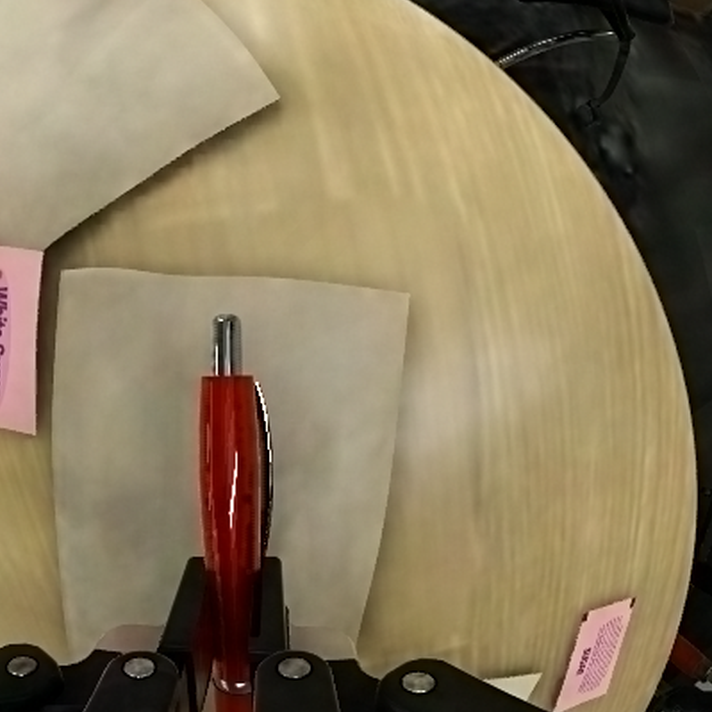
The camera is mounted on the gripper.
Which is closest to the camera between the red pen at (223,414) and point (354,125)?
Answer: red pen at (223,414)
Which is closest to the camera between point (79,295) and point (536,397)?
Answer: point (79,295)
Which is closest to the camera between point (486,132) and point (261,414)?
Answer: point (261,414)
Find the distance between point (56,131) and the camera. Measure in centimetres. A rough figure will do. Number only.
Answer: 11
How far is point (11,248) from where the picture was taken in centimetres? A rough figure will do. Number only.
Answer: 10
